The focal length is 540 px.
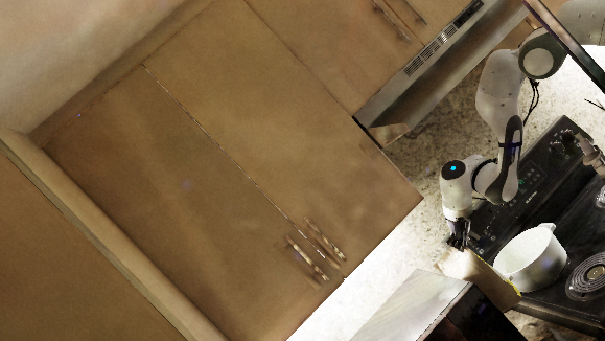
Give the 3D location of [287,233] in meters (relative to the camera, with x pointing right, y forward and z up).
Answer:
(-0.048, 1.779, -0.210)

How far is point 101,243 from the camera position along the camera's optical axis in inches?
52.14

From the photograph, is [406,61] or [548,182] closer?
[406,61]

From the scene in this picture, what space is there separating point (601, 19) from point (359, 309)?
133.7 centimetres

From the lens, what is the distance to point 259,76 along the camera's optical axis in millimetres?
1799

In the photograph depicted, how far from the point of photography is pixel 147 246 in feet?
5.57

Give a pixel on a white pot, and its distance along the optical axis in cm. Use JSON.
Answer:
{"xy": [536, 244], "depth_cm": 204.8}

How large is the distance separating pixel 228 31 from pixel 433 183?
1.03 metres

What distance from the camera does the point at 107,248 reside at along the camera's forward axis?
1.33 metres

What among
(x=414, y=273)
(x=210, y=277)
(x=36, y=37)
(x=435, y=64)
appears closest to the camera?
(x=36, y=37)

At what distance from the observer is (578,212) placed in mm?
2123

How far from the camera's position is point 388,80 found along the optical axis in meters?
1.89

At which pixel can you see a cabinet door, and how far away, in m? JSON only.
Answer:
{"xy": [165, 148], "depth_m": 1.729}

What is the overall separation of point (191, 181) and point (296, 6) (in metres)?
0.70

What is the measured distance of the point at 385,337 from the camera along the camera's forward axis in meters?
1.83

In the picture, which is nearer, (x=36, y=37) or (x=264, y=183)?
(x=36, y=37)

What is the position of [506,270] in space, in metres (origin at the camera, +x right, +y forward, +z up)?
(0.777, 2.045, -0.380)

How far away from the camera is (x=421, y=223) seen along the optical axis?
218.1cm

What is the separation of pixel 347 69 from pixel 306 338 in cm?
102.7
